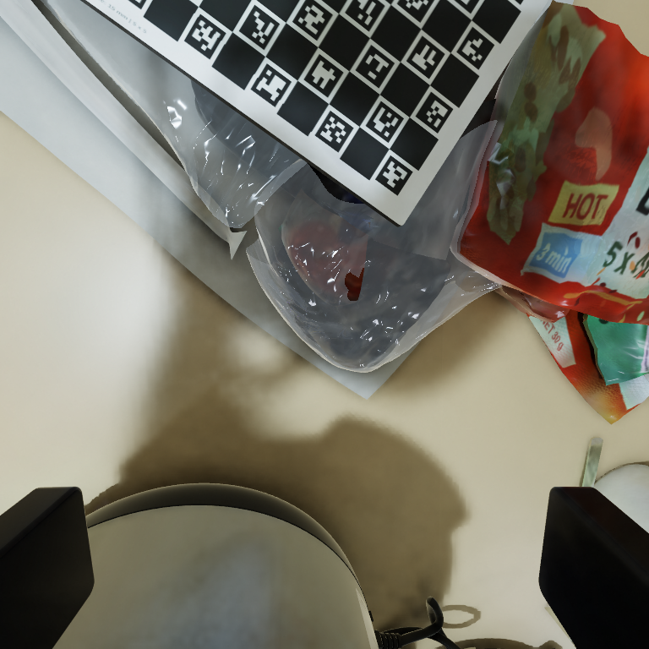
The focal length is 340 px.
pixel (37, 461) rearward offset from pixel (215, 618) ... 94 millimetres
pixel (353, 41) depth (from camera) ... 182 millimetres
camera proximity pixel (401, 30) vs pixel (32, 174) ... Pixel (401, 30)
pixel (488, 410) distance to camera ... 304 millimetres
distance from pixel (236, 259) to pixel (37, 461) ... 214 millimetres
